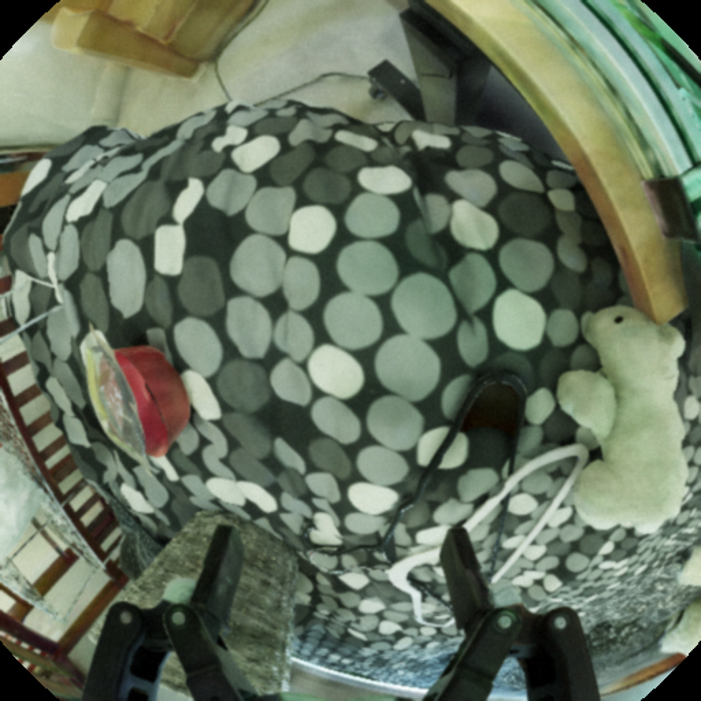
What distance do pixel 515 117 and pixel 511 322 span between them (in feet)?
2.940

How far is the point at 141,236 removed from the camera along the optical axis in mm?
257

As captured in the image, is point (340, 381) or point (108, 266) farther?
point (108, 266)

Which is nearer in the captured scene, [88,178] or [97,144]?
[88,178]

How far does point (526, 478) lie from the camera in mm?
225

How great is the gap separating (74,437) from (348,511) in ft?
2.061

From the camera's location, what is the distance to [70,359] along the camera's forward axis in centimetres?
35.2

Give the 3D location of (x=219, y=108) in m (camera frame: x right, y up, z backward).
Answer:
(-0.204, 0.377, -0.357)

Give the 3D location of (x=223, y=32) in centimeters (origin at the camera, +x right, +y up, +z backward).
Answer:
(-47.5, 119.4, -66.7)

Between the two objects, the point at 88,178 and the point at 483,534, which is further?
the point at 88,178

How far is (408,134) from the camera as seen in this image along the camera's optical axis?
0.891ft

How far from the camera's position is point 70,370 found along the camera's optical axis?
36.4 cm

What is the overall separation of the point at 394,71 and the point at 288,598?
1146 mm

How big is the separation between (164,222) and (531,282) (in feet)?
1.092

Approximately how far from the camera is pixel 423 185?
0.237 meters

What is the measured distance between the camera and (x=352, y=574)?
1.138ft

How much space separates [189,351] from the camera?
256mm
